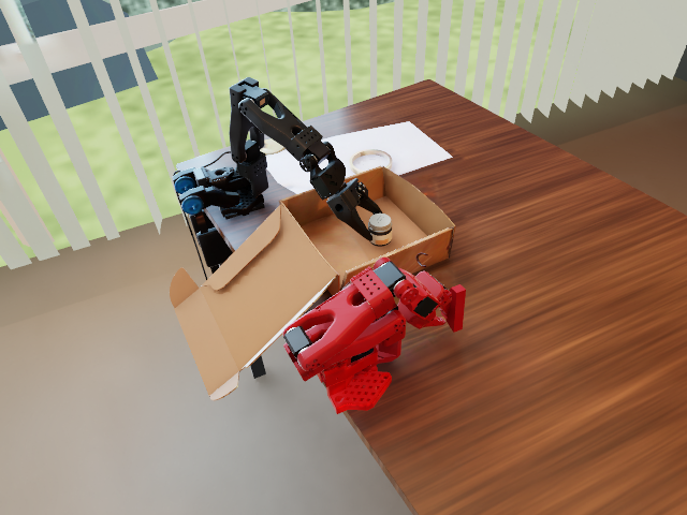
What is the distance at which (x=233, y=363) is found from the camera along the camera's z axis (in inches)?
30.51

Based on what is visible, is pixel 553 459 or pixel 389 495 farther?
pixel 389 495

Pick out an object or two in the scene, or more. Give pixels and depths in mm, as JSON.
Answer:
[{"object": "cream ring", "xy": [383, 155], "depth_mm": 1081}]

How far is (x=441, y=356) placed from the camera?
0.705 meters

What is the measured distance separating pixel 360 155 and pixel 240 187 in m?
0.279

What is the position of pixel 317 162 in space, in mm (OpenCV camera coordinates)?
(-42, -151, 796)

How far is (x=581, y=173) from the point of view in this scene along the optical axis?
101.2 centimetres

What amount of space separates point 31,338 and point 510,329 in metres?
1.675

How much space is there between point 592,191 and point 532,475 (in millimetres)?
602

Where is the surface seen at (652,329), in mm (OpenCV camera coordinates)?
(446, 105, 722)

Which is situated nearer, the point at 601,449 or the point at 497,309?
the point at 601,449

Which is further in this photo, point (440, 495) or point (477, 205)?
point (477, 205)

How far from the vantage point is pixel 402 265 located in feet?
2.619

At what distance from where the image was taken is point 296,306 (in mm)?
756

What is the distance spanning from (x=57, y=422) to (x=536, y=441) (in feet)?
4.698

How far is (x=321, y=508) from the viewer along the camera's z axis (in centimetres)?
128.1

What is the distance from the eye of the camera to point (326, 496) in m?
1.302

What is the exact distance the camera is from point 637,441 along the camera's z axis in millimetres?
603
